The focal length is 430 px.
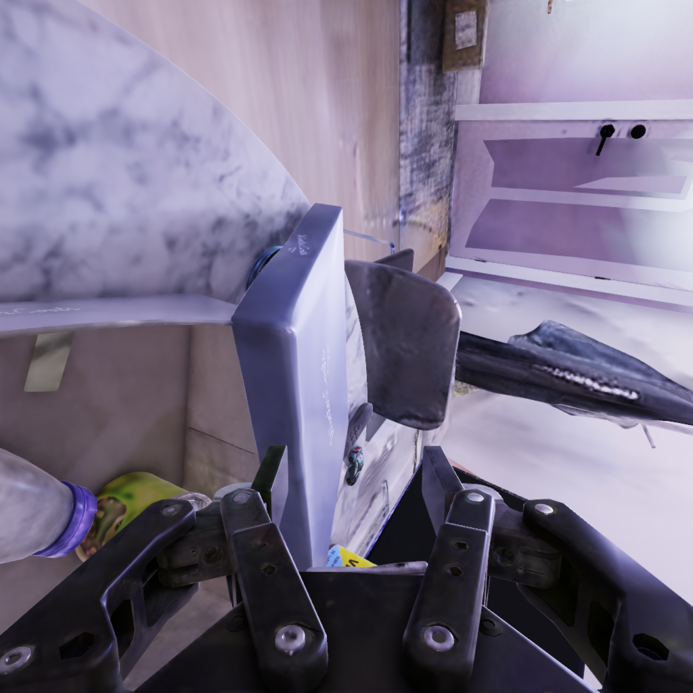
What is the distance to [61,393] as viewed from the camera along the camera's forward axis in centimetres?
27.7

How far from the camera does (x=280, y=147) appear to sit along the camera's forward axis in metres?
1.459

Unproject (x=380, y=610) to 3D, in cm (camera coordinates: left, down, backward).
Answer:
(-0.7, 5.5, -8.9)

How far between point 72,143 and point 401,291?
31.49 inches

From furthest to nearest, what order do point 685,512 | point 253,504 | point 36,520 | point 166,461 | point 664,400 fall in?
point 685,512 → point 664,400 → point 166,461 → point 36,520 → point 253,504

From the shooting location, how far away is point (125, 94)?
0.884 ft

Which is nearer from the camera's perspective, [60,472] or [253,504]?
[253,504]

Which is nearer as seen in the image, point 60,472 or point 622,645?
point 622,645

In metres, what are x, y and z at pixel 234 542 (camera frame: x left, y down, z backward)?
(0.026, 0.046, -0.100)

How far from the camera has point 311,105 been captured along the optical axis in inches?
60.80

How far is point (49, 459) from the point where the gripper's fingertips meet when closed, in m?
0.225

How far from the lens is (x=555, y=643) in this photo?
105.8cm

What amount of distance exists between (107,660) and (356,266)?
1.033 m

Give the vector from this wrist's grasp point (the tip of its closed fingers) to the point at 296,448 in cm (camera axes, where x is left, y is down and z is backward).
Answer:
(3.6, 1.7, -9.8)

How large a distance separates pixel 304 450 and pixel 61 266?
7.58 inches

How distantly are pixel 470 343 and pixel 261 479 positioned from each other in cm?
159.0

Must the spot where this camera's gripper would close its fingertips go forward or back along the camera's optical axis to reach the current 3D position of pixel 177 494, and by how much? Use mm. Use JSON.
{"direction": "forward", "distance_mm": 138}

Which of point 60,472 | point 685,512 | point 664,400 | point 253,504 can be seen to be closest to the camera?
point 253,504

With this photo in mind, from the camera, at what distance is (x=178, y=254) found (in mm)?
331

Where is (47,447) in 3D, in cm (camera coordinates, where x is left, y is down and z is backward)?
(19.4, 6.6, -27.7)

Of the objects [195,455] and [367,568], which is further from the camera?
[195,455]

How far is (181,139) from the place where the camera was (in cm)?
31.0

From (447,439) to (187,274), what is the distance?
5.756 ft

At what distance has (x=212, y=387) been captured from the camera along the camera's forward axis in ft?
1.163

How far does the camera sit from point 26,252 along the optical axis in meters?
0.244

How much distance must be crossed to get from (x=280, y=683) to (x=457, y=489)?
0.082 m

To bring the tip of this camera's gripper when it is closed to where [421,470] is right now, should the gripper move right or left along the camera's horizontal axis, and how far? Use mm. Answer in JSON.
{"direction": "right", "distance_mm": 256}
